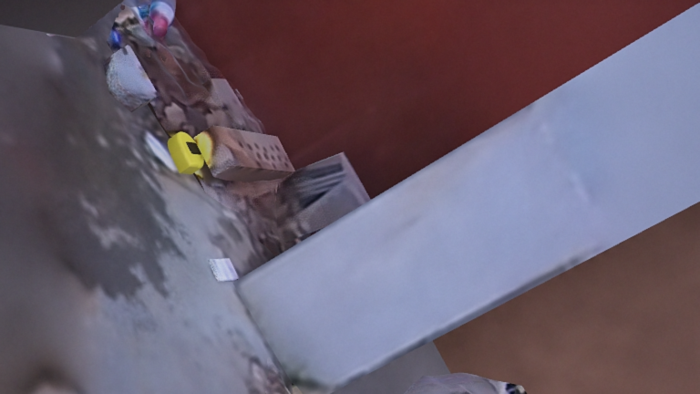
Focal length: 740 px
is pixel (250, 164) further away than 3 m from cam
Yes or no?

No.

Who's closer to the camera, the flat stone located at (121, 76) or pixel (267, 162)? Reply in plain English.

the flat stone located at (121, 76)

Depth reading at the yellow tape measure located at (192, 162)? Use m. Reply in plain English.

1.35 m from the camera.

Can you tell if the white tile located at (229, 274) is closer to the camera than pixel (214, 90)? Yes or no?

Yes.

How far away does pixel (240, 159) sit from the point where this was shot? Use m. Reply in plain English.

The depth is 1.41 m.

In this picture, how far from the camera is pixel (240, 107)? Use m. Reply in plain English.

That's 1.63 m.

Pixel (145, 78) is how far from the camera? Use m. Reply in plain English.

Close to 1.36 m.

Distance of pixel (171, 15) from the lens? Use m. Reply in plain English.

Approximately 1.54 m.

